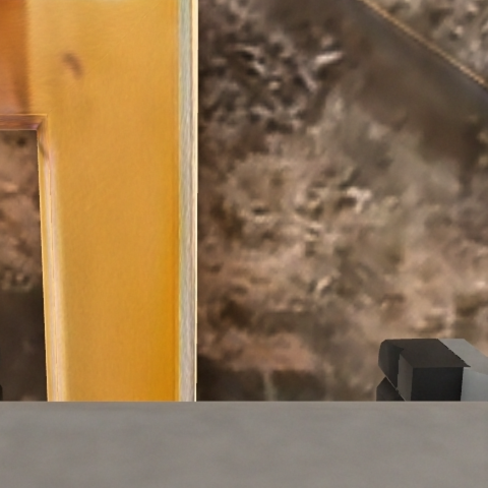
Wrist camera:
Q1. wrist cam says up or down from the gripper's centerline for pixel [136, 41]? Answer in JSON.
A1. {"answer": "up"}

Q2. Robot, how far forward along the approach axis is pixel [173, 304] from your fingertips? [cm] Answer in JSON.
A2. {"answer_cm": 5.4}

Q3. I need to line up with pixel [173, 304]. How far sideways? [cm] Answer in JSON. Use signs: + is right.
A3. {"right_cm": -0.2}

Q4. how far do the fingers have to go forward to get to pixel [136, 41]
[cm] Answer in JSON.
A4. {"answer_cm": 5.2}

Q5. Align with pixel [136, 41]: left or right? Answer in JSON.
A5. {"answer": "left"}

